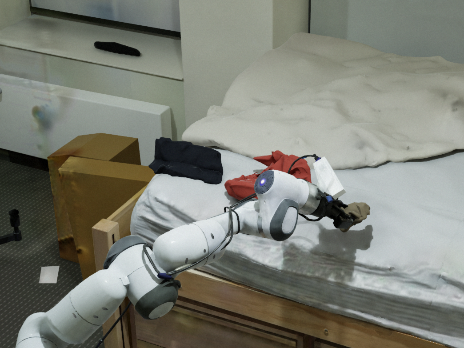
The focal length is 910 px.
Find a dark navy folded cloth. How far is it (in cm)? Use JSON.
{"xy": [174, 161], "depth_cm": 294.9}
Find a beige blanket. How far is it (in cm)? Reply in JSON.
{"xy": [434, 113], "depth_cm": 316.4}
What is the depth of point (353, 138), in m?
2.98
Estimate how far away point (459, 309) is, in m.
2.48
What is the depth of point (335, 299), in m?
2.65
